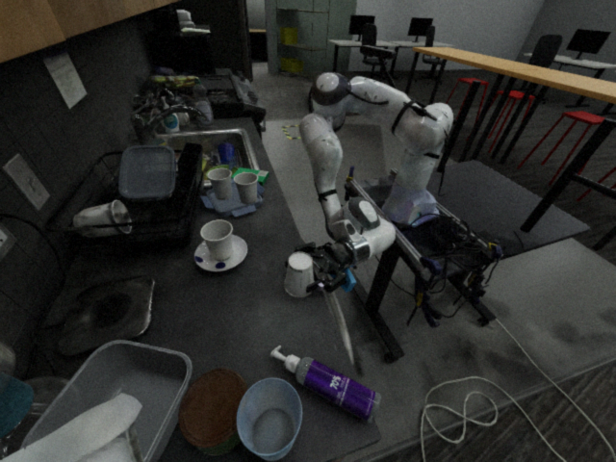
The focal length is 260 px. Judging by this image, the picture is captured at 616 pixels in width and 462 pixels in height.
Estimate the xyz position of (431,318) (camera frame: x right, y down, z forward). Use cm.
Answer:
(38.1, 26.8, 79.9)

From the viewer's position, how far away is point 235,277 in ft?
2.211

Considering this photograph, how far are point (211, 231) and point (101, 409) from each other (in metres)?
0.405

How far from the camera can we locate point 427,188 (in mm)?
1217

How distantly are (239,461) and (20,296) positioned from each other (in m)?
0.528

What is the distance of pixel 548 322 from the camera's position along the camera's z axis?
5.201ft

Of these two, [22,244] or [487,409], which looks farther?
[487,409]

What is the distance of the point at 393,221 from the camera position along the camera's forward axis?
98.2cm

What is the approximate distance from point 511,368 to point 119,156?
217.0 cm

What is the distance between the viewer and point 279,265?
71.2 centimetres

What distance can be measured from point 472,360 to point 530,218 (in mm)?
856

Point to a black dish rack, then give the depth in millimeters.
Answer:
(150,221), 639 millimeters

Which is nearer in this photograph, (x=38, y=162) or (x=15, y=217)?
(x=15, y=217)

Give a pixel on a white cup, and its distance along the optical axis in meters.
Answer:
(301, 271), 0.588 meters

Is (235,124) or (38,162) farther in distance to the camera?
(235,124)

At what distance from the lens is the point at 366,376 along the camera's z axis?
131.3 centimetres

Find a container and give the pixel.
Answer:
(148, 184)

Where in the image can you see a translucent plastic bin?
[172,371]

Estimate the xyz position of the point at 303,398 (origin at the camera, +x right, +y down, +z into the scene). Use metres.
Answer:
(-0.008, 0.308, 0.476)

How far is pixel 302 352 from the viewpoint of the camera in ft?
1.764

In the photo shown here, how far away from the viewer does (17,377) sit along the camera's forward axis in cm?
48.0
